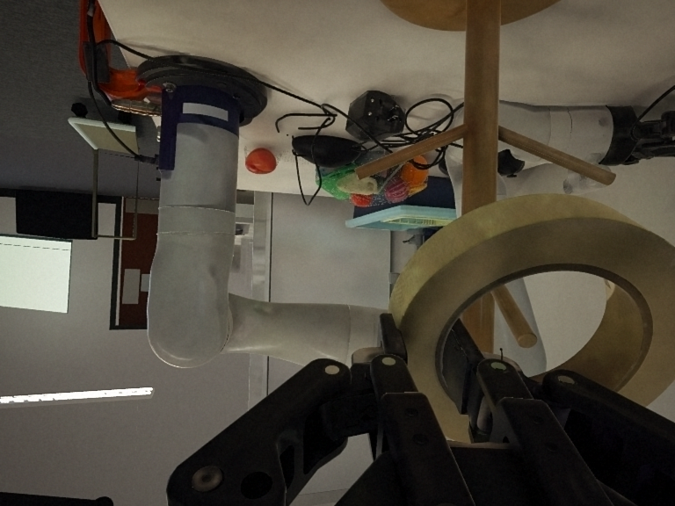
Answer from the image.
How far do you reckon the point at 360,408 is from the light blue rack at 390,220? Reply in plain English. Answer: About 37.8 inches, straight-line.
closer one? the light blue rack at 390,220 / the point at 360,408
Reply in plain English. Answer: The point at 360,408 sits closer.
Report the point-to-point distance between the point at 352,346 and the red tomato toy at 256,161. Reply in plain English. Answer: That's roughly 17.0 inches.
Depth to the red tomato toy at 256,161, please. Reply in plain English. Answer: The red tomato toy at 256,161 sits about 29.7 inches away.
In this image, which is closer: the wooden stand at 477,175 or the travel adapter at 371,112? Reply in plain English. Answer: The wooden stand is nearer the lens.
